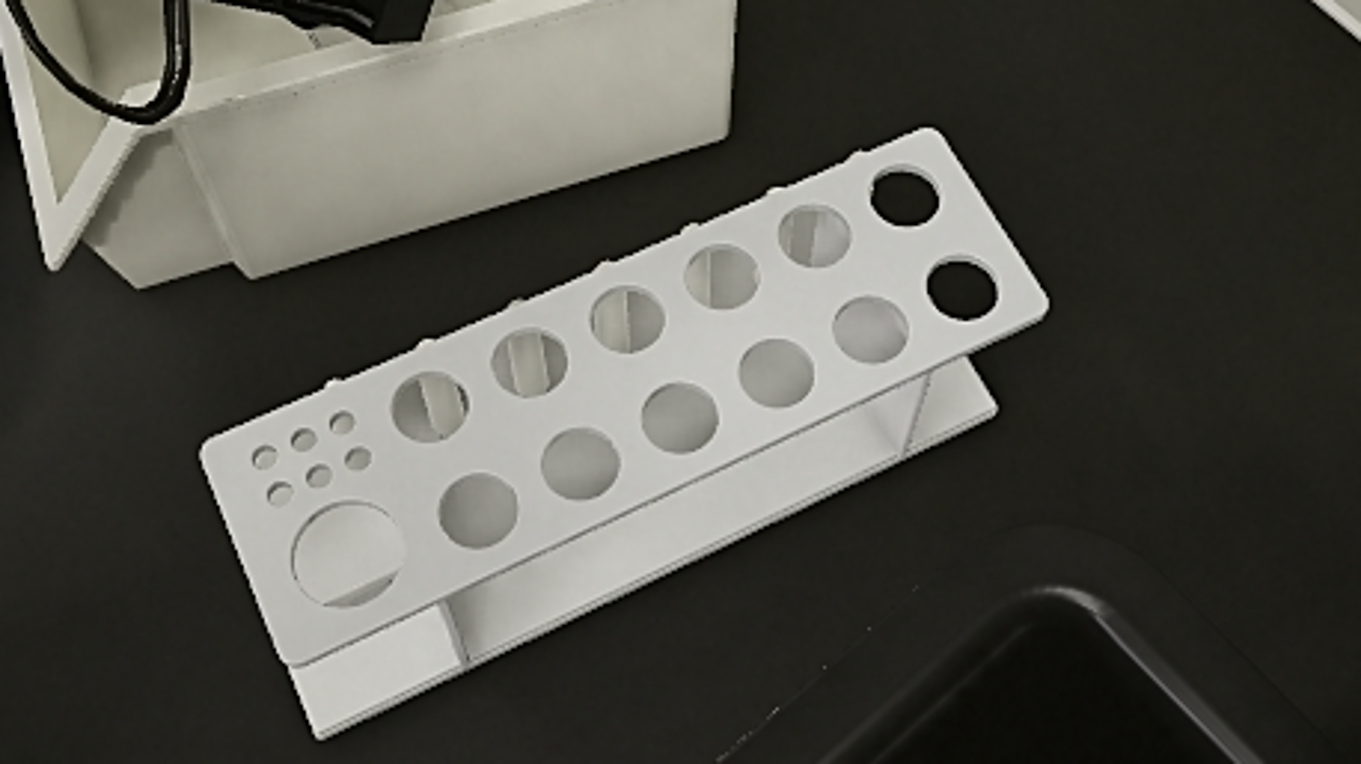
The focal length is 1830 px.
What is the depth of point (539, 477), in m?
0.506
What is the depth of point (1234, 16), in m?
0.695
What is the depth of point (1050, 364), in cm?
62.5
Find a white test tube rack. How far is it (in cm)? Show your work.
Location: (426, 530)
Opposite edges: (256, 594), (1009, 238)
Size in the image = sqrt((1009 - 256)**2 + (594 - 238)**2) = 833 px
Real size ~ 23.7 cm
Distance from the camera = focal length * real size / size in the image = 1830 * 23.7 / 833 = 52.1 cm
